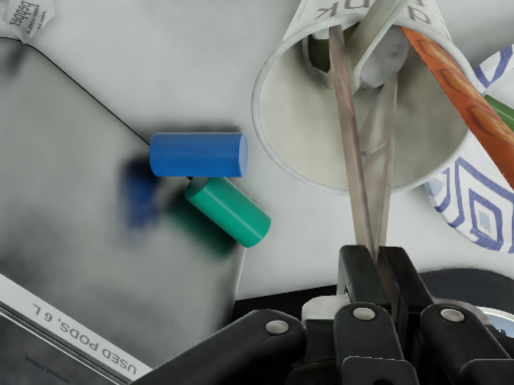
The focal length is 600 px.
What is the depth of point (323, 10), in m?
0.234
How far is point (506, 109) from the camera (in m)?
0.345
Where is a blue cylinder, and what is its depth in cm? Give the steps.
Position in the image: (225, 154)
Edges: (148, 154), (247, 154)
Span in the image = 247 - 148 = 99 px
Real span: about 6.5 cm
Distance from the camera = focal length * real span / span in the image = 600 * 6.5 / 99 = 39.4 cm
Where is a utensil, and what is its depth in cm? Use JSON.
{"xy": [337, 64], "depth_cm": 21.7}
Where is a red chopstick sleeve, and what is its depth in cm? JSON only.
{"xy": [502, 150], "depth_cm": 14.2}
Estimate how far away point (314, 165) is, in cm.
27.5
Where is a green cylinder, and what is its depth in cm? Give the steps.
Position in the image: (239, 219)
Edges: (215, 223), (241, 191)
Span in the image = sqrt((241 - 215)^2 + (223 - 191)^2) = 41 px
Real span: about 2.9 cm
Distance from the camera = focal length * real span / span in the image = 600 * 2.9 / 41 = 42.4 cm
